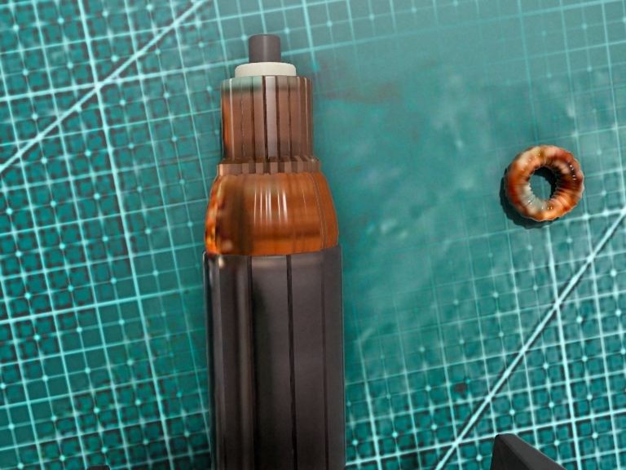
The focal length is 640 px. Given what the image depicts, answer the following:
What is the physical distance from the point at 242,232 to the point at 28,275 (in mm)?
59

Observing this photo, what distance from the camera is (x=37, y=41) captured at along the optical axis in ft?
0.466

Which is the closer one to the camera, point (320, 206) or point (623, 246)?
point (320, 206)

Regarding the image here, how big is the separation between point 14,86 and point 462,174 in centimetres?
10.4

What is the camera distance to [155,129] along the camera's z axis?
0.145m

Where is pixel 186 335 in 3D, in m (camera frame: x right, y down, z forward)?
(-0.030, 0.024, 0.150)

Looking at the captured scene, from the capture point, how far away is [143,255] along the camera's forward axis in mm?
148

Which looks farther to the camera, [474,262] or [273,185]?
[474,262]

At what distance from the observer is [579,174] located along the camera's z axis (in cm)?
14.5

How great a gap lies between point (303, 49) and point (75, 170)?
5.9 cm

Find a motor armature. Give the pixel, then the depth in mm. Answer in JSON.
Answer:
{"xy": [266, 363], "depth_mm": 122}

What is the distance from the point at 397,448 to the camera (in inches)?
6.15

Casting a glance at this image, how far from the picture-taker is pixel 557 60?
149 mm

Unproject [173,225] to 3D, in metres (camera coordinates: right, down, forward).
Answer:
(-0.032, -0.002, 0.148)

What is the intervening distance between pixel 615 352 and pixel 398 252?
0.060 meters

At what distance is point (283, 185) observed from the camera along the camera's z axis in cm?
12.2

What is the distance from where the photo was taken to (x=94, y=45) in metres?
0.143

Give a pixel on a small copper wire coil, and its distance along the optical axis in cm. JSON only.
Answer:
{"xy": [531, 161], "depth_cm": 14.4}
